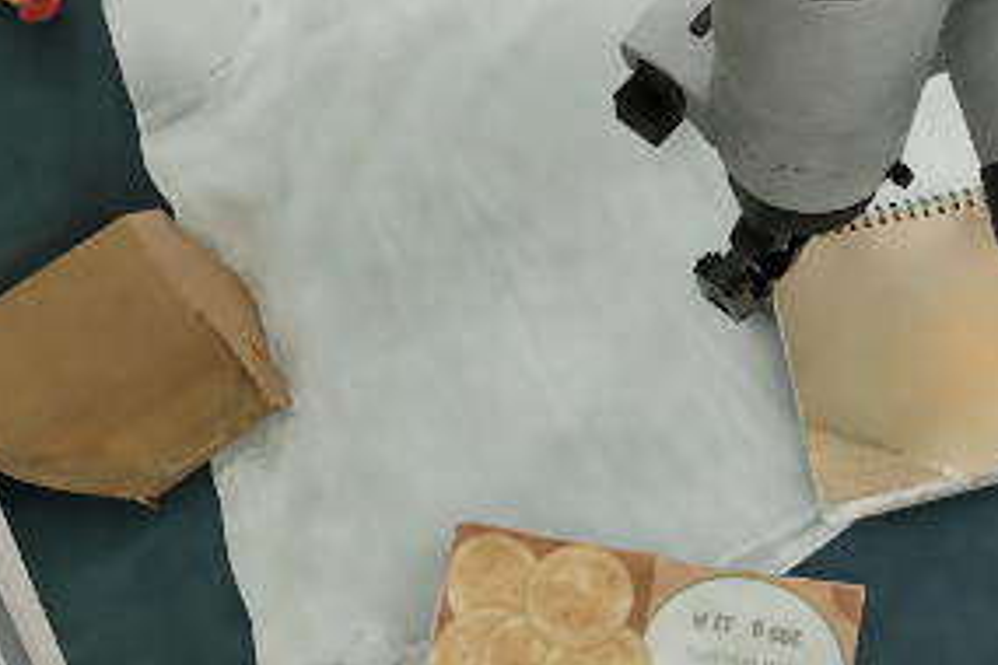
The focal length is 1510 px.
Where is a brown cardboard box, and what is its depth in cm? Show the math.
Pixel: (110, 337)
Edge pixels: (36, 273), (176, 482)
Apparent size = √((176 − 36)² + (482 − 273)²) = 252 px
True size ≈ 12.8 cm
Depth = focal length × true size ÷ apparent size = 1510 × 12.8 ÷ 252 = 76.7 cm
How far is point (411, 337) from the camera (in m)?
0.816
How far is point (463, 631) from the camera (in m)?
0.708
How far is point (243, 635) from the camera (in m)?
0.760
